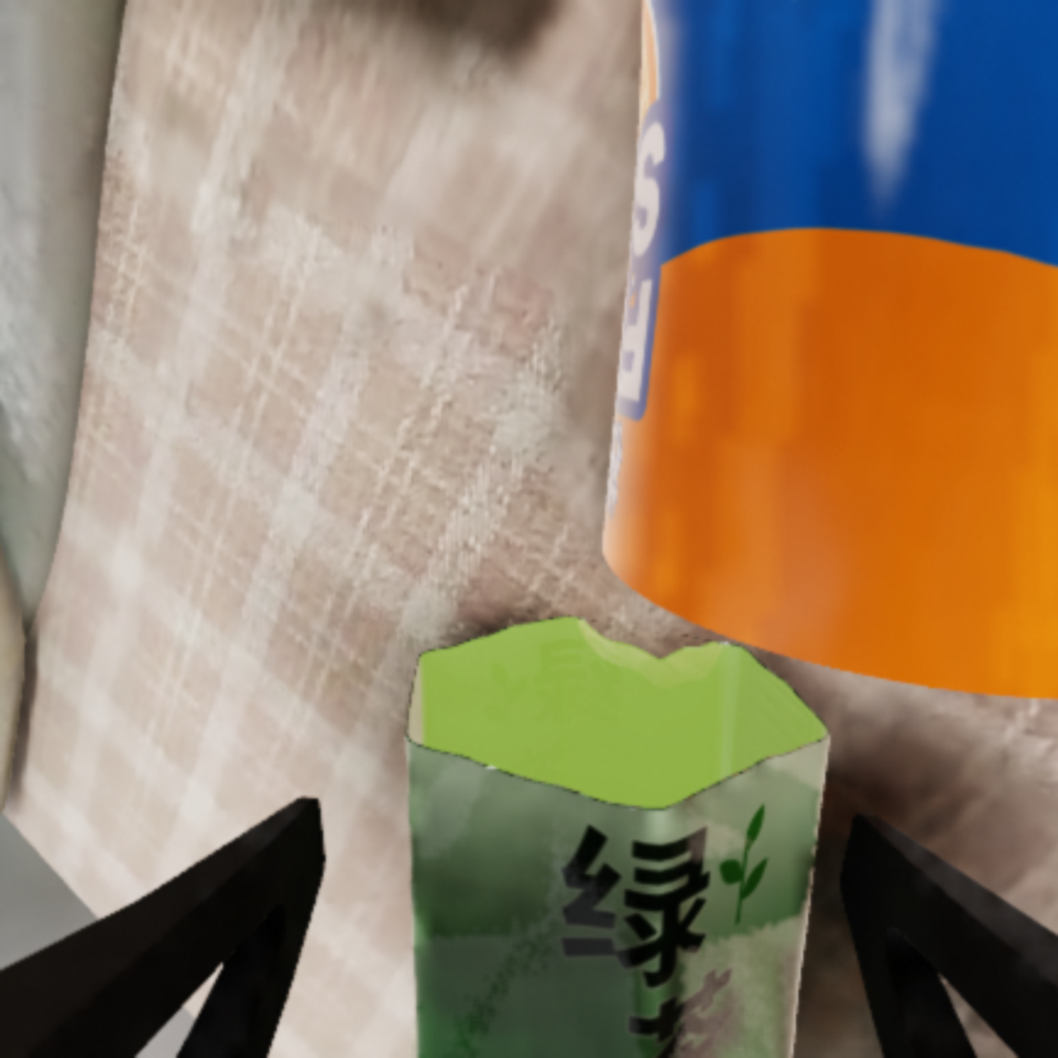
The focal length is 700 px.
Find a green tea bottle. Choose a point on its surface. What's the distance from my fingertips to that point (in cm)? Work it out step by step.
Where the fingertips would meet: pixel (579, 837), depth ≈ 10.7 cm
Green tea bottle: pixel (586, 870), depth ≈ 7.9 cm
Forward = object depth - fingertip depth = 7.9 - 10.7 = -2.8 cm
Right of the fingertips ≈ -0.1 cm
Down from the fingertips ≈ -0.9 cm
Total distance = sqrt(forward^2 + right^2 + down^2) = sqrt((-2.8)^2 + (-0.1)^2 + (-0.9)^2) = 2.9 cm
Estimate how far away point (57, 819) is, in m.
0.227
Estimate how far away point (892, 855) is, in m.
0.090
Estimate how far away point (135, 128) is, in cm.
14.9
